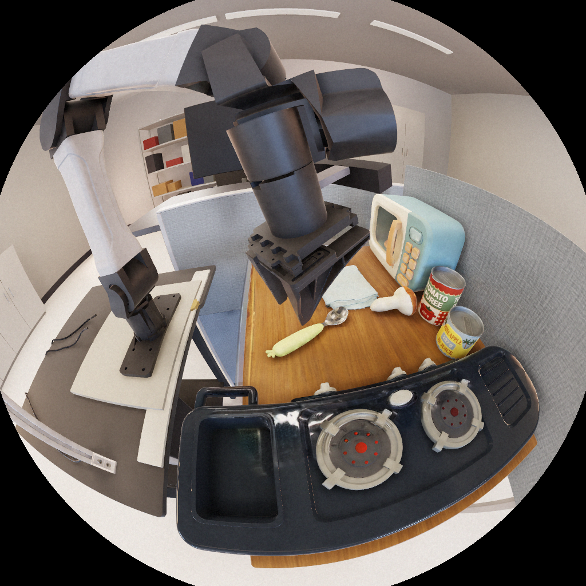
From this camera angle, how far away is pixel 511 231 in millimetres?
188

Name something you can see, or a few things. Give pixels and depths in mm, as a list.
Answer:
- dark navy toy stove [375, 480]: 121 mm
- mushroom [398, 301]: 326 mm

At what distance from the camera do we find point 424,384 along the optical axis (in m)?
0.19

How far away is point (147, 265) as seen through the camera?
0.850 feet

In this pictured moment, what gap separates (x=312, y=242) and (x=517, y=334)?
1.141 feet

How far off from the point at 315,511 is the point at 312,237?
0.23 m

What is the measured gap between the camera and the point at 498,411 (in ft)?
0.45

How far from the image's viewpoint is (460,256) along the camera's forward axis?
1.049 feet

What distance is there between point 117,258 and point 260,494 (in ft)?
1.03

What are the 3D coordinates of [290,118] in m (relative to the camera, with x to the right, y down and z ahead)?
(-0.002, -0.120, 0.112)

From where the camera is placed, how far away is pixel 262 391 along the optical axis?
0.25m

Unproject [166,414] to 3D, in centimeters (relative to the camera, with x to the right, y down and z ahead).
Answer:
(-16.7, 16.0, 21.6)

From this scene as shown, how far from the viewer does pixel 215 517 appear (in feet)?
0.34

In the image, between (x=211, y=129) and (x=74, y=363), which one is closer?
(x=74, y=363)

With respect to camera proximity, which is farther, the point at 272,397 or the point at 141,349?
the point at 141,349

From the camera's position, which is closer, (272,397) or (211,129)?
(272,397)

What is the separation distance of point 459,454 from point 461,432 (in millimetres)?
24

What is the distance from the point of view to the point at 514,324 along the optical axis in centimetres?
20.0
